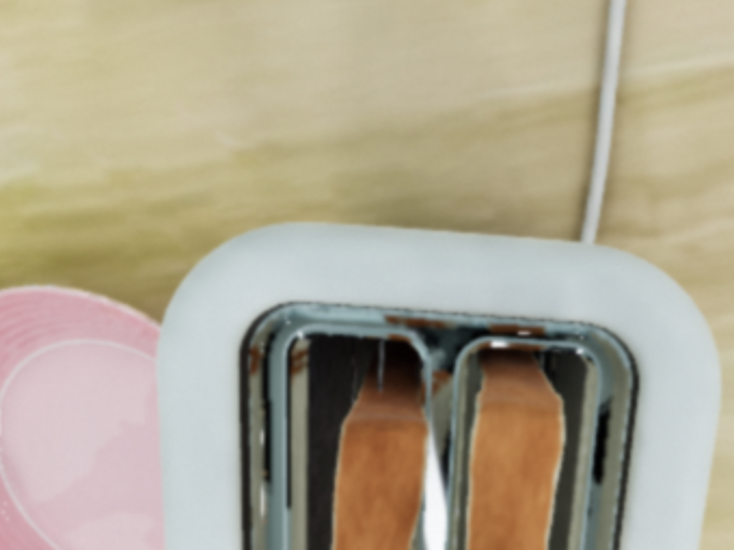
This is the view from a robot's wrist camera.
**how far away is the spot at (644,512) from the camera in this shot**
0.105 m, roughly.

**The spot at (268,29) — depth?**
Somewhere near 0.294 m.

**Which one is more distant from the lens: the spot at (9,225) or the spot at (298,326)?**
The spot at (9,225) is farther.

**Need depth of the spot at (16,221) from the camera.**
It's 0.331 m away.

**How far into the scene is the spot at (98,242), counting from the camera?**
Approximately 0.321 m.

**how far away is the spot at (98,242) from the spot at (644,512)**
I get 0.291 m.

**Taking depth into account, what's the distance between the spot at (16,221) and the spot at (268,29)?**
0.157 m

